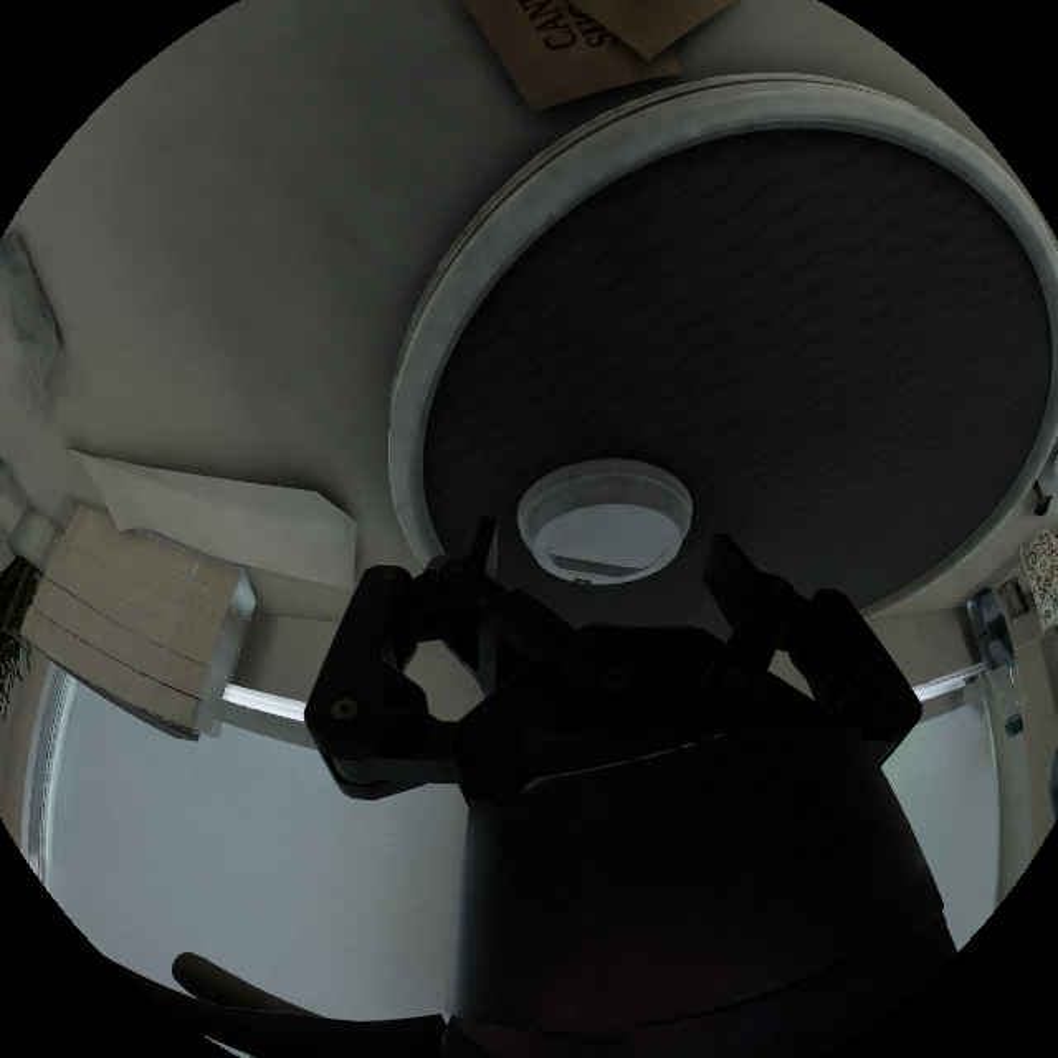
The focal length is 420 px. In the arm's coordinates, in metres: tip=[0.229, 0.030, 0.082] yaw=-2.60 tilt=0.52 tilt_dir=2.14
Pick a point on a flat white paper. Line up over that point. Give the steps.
Flat white paper: at (296, 536)
Going straight down, the gripper lands at: (601, 509)
Offset right in the picture: about -0.210 m
Offset up in the picture: about -0.107 m
Picture right, in the arm's axes = (cos(yaw), sin(yaw)) = (cos(-2.60), sin(-2.60)) = (-0.857, -0.516)
Picture up, in the arm's axes = (-sin(yaw), cos(yaw)) = (0.516, -0.857)
Move = offset right * picture right + offset up * picture up = -0.210 * (-0.857, -0.516) + (-0.107) * (0.516, -0.857) = (0.125, 0.200) m
Target = tip + move = (0.229, 0.030) + (0.125, 0.200) = (0.354, 0.230) m
Length of the move = sqrt(0.125^2 + 0.200^2) = 0.236 m
Lined up before moving (within 0.02 m)? 0.236 >= 0.02, so no
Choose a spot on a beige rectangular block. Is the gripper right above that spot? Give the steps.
Beige rectangular block: at (204, 632)
Going straight down, the gripper lands at: (601, 509)
Offset right in the picture: about -0.323 m
Offset up in the picture: about -0.166 m
Picture right, in the arm's axes = (cos(yaw), sin(yaw)) = (cos(-2.60), sin(-2.60)) = (-0.857, -0.516)
Picture up, in the arm's axes = (-sin(yaw), cos(yaw)) = (0.516, -0.857)
Move = offset right * picture right + offset up * picture up = -0.323 * (-0.857, -0.516) + (-0.166) * (0.516, -0.857) = (0.191, 0.309) m
Target = tip + move = (0.229, 0.030) + (0.191, 0.309) = (0.420, 0.339) m
Length of the move = sqrt(0.191^2 + 0.309^2) = 0.363 m
Lined up (within 0.02 m)? 0.363 >= 0.02, so no
